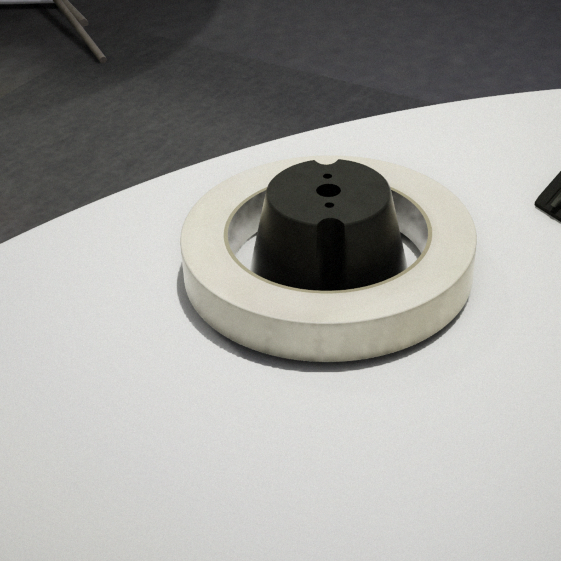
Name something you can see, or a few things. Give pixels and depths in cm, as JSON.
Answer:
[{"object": "cream white masking tape", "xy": [390, 323], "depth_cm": 36.8}]

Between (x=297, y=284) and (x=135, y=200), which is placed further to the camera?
(x=135, y=200)

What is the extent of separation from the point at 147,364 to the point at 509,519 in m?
0.137

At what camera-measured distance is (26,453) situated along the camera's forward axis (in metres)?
0.344

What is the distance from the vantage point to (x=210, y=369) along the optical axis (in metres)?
0.374

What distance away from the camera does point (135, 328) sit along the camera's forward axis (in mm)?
394

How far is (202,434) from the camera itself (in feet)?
1.144

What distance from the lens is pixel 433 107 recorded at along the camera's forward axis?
0.523 metres

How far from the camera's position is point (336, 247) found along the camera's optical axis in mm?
384

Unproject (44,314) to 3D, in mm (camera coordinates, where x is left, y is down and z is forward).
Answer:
(89, 13, 402)

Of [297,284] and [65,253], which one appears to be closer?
[297,284]

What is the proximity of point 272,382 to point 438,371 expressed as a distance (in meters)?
0.058

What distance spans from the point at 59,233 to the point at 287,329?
0.128 meters

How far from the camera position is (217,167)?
19.05 inches

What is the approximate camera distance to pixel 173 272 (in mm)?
421

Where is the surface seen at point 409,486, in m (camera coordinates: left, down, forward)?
(-0.040, 0.064, 0.328)

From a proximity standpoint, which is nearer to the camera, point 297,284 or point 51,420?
point 51,420

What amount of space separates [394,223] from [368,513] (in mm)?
118
